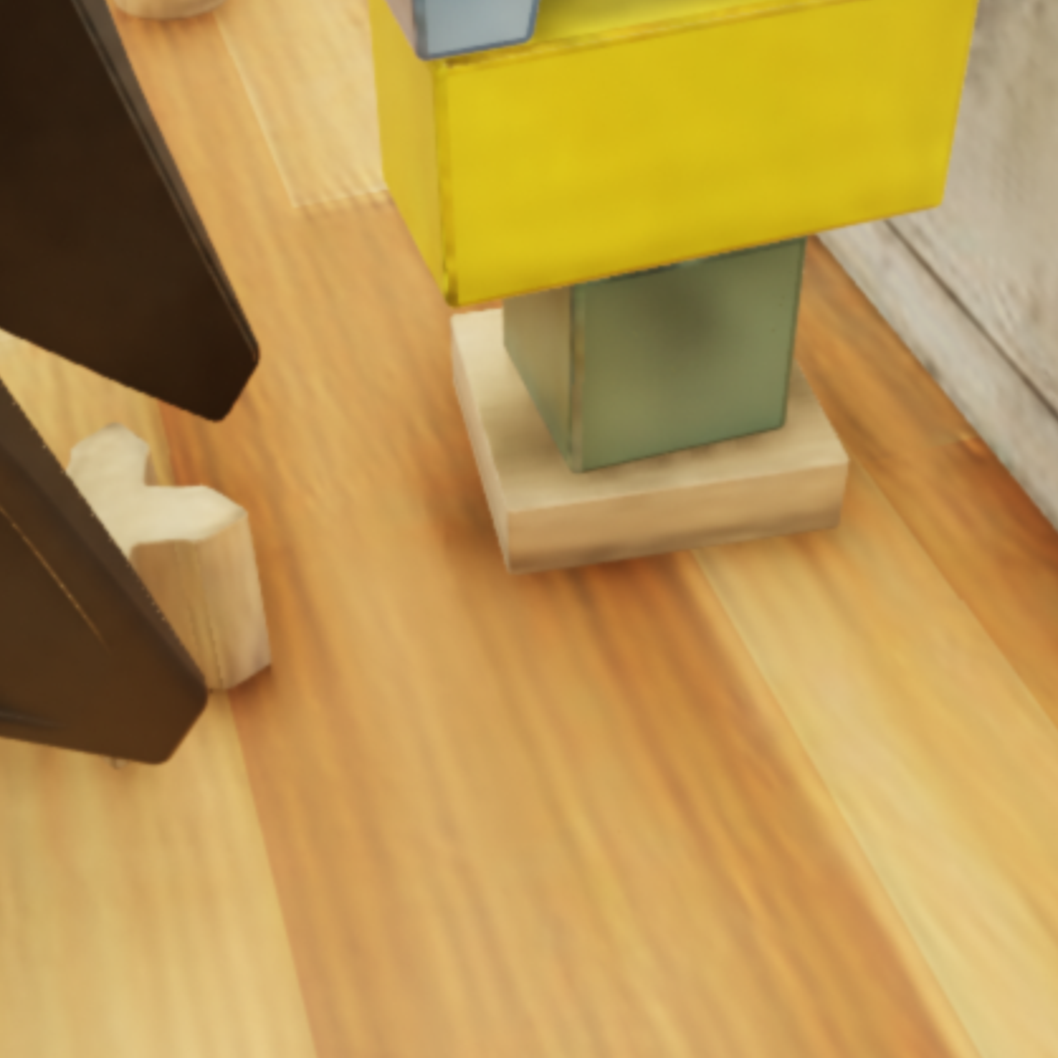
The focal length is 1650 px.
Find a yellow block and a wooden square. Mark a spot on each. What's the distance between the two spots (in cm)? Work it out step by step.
Yellow block: pixel (651, 135), depth ~ 17.2 cm
Wooden square: pixel (636, 502), depth ~ 20.5 cm
Offset across the image ~ 3.8 cm
Depth offset = 20.5 - 17.2 = 3.3 cm
Distance = sqrt(offset across the image**2 + depth offset**2) = sqrt(3.8**2 + 3.3**2) = 5.0 cm
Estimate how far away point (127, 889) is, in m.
0.18
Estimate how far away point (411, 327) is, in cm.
25.1
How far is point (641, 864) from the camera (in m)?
0.18
